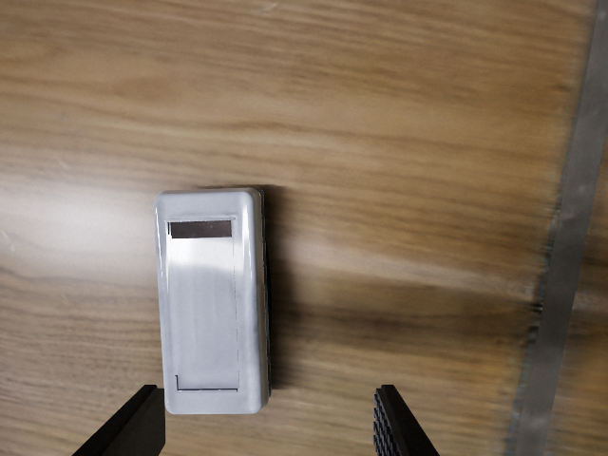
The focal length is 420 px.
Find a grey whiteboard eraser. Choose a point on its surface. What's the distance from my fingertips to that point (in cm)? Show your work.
Where the fingertips would meet: at (271, 399), depth ≈ 15.7 cm
Grey whiteboard eraser: at (192, 223), depth ≈ 19.6 cm
Ahead = object depth - fingertip depth = 19.6 - 15.7 = 3.9 cm
Right of the fingertips ≈ -4.0 cm
Down from the fingertips ≈ -6.6 cm
Straight-line distance = √(ahead² + right² + down²) = √(3.9² + (-4.0)² + (-6.6)²) = 8.6 cm
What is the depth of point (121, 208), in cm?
22.7
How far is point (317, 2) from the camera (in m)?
0.214
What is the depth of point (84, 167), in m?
0.226
